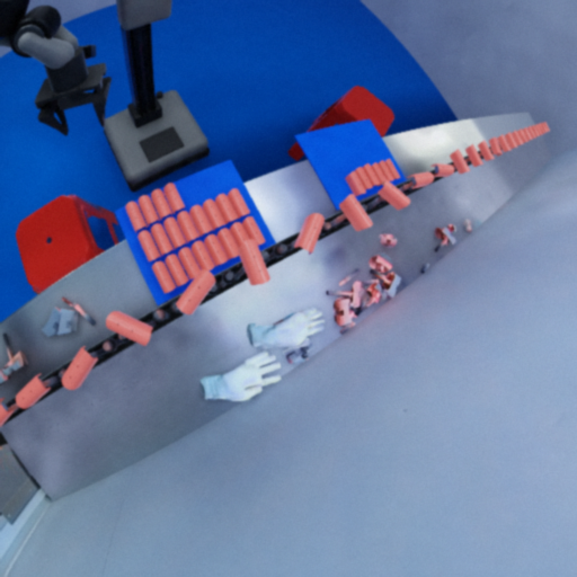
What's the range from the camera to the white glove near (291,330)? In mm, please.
around 695 mm
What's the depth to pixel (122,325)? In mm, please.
around 385 mm
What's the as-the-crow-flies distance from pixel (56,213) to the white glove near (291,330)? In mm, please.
around 945 mm
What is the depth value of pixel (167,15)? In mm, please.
around 560 mm
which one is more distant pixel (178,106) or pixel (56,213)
pixel (178,106)
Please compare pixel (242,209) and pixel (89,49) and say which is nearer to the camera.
pixel (89,49)
